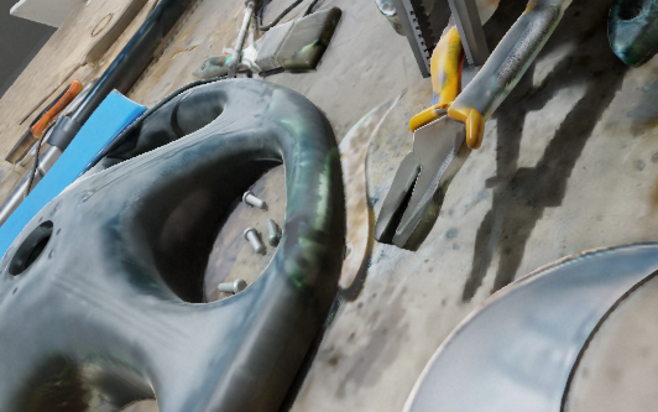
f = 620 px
| more distant of the white plank at <52, 4> / the pliers at <458, 124> | white plank |
| estimated depth of the fan blade wheel at <546, 324> (cm) | 24.7 |
| camera range to the point at <598, 369> (cm) | 22.7 |
| proximity winner the point at <132, 178> vs the point at <97, 30> | point at <132, 178> |
| front-most of the point at <251, 48>, the point at <90, 60> | point at <251, 48> |
| distance from camera to the point at <512, 45> (cm) | 27.0 |
| the point at <578, 410> z distance from camera (cm) | 22.4 |
| the point at <132, 178>–the white plank at <52, 4> distance (cm) | 124.8 |
